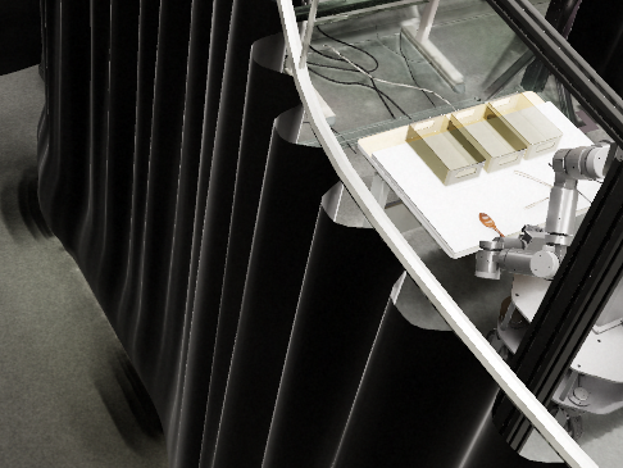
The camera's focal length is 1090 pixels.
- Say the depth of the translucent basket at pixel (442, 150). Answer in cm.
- 377 centimetres
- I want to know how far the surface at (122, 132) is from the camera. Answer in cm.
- 323 centimetres
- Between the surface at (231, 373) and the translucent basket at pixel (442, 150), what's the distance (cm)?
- 197 centimetres
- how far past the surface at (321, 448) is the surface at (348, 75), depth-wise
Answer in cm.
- 325 centimetres
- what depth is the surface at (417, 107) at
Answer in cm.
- 494 centimetres
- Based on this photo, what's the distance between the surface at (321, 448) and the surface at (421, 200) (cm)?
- 187 centimetres
